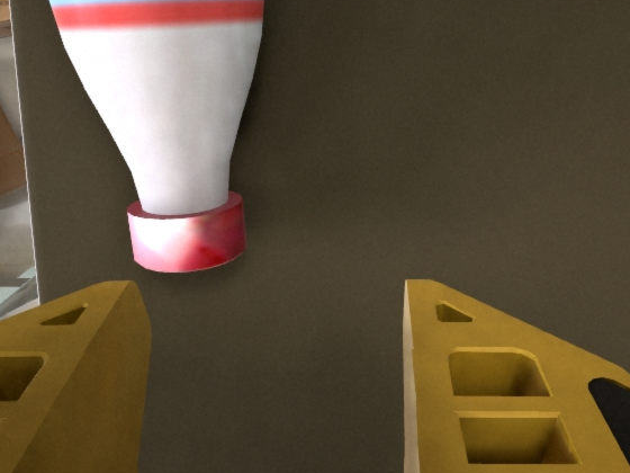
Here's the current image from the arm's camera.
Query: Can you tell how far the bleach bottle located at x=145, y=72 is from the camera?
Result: Roughly 140 mm.
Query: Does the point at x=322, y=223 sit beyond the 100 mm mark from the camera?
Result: Yep
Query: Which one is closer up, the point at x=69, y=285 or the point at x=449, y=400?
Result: The point at x=449, y=400 is closer.
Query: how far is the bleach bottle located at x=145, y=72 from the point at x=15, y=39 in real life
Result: Close to 58 mm.
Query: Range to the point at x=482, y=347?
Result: About 85 mm.
